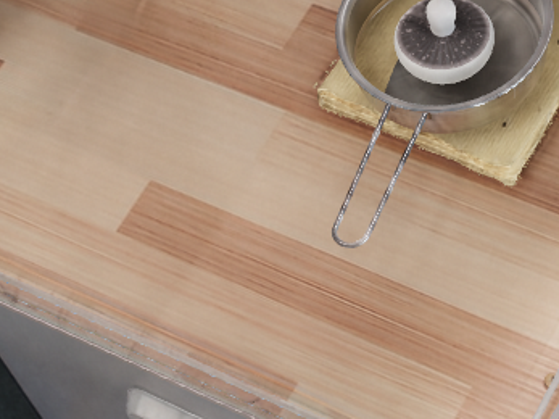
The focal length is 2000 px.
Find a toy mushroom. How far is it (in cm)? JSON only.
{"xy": [455, 31], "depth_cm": 90.9}
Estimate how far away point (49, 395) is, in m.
1.12
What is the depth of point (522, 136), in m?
0.90
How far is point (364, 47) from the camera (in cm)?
94.1
